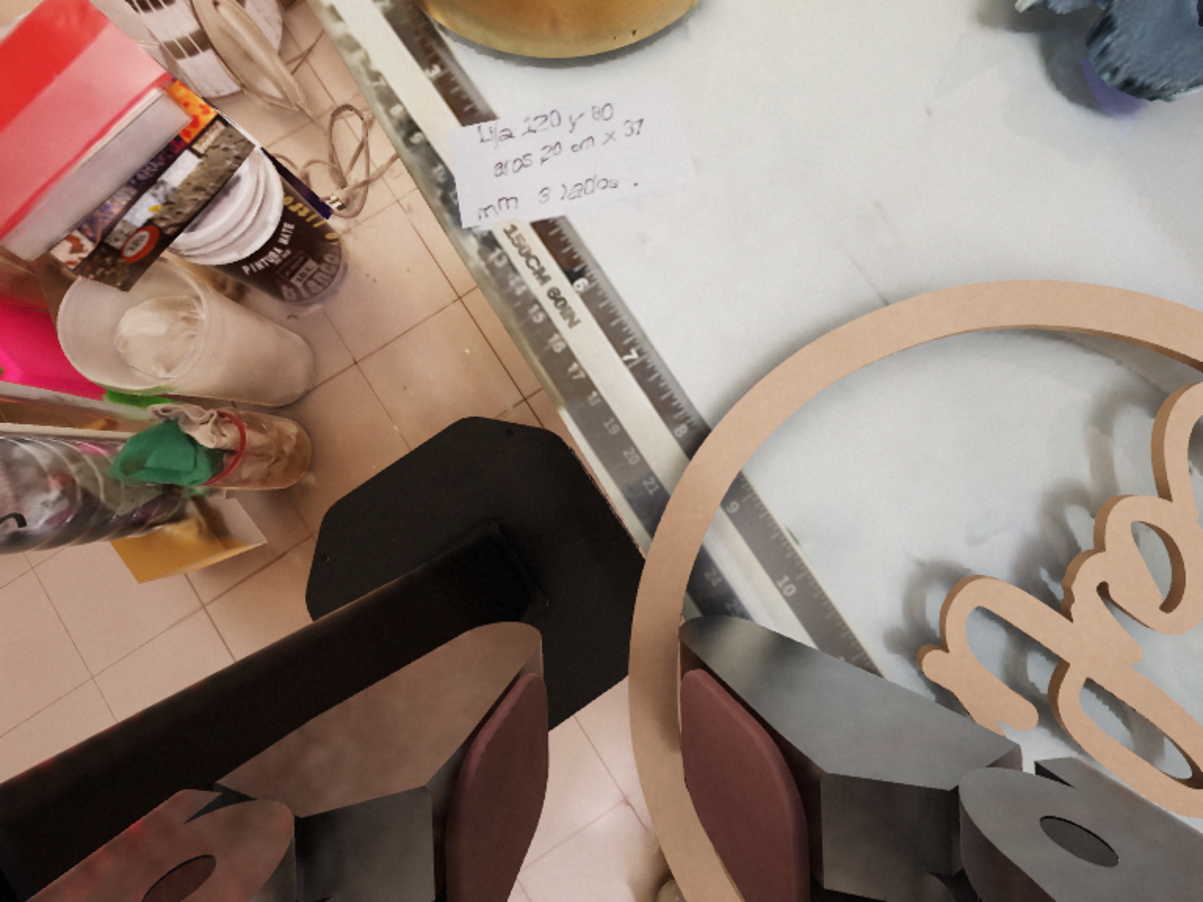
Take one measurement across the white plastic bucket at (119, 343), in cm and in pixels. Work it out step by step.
Real span ≈ 21.3 cm
Edges: (182, 394), (192, 274)
Span in the image = √((192 - 182)² + (394 - 274)²) = 120 px
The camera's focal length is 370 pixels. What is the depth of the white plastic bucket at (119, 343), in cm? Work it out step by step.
Distance = focal length × real span / span in the image = 370 × 21.3 / 120 = 65.7 cm
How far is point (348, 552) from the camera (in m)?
0.64
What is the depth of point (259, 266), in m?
0.76
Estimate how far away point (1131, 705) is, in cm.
8.9
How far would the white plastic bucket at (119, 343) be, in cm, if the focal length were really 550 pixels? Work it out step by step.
Distance = focal length × real span / span in the image = 550 × 21.3 / 120 = 97.6 cm
